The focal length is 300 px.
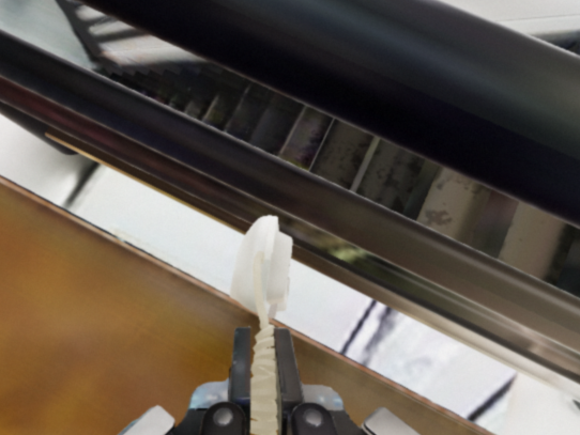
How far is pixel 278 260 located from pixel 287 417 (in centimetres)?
7.8

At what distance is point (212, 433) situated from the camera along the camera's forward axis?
0.069 m

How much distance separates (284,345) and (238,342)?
0.017 meters

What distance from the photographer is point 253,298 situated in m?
0.141

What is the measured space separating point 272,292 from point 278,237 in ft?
0.095

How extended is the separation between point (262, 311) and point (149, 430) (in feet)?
0.200

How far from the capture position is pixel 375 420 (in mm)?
77

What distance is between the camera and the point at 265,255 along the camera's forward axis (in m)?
0.149

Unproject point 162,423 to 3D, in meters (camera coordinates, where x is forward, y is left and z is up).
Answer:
(0.068, 0.034, -0.055)

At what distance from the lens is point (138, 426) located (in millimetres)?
66

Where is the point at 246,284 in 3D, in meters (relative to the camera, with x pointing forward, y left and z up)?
(0.145, 0.025, -0.039)

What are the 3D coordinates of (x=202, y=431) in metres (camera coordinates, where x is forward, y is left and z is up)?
(0.069, 0.024, -0.057)

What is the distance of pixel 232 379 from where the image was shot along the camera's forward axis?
3.51 inches

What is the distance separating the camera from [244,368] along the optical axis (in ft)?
0.308

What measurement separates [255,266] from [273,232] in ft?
0.087

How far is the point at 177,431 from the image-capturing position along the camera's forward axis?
0.073 meters

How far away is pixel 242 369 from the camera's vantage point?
9.3 cm
